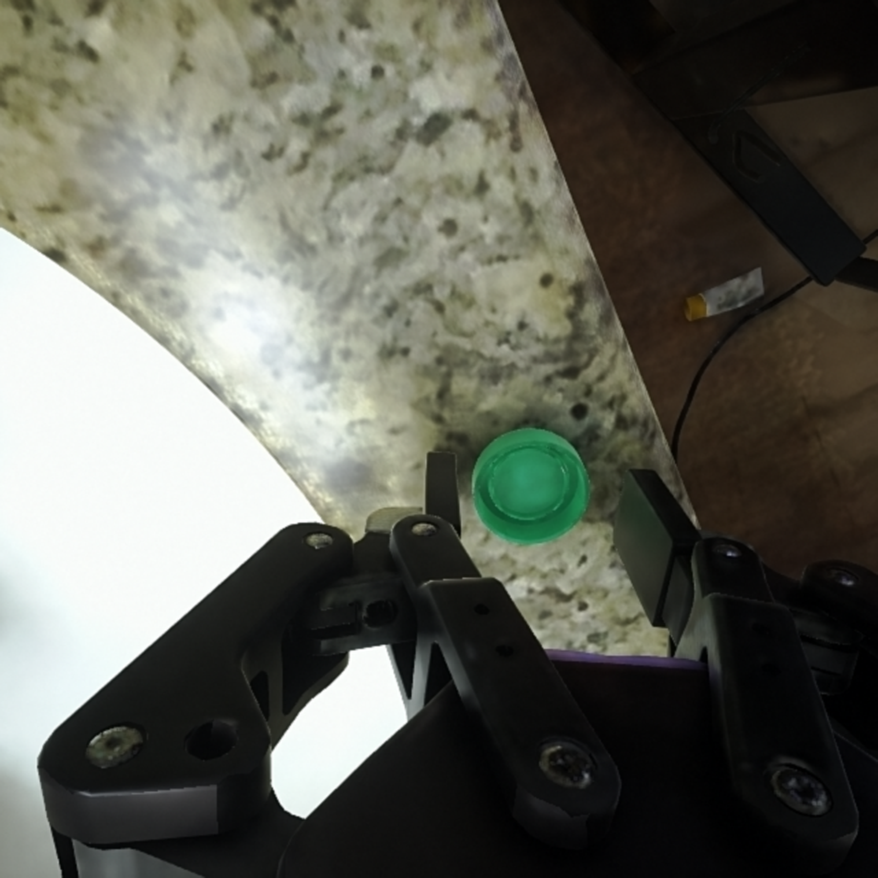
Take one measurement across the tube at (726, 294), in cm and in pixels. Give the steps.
Real size ≈ 12.0 cm
Edges: (683, 309), (762, 283)
Apparent size = √((762 - 683)² + (309 - 283)²) = 83 px
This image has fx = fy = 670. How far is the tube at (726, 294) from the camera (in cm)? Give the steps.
Distance from the camera = focal length · real size / apparent size = 670 · 12.0 / 83 = 96.9 cm
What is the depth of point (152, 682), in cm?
8.2
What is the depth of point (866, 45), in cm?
41.1
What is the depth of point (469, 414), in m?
0.17
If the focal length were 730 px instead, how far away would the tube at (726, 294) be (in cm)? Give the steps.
Distance from the camera = focal length · real size / apparent size = 730 · 12.0 / 83 = 105.5 cm
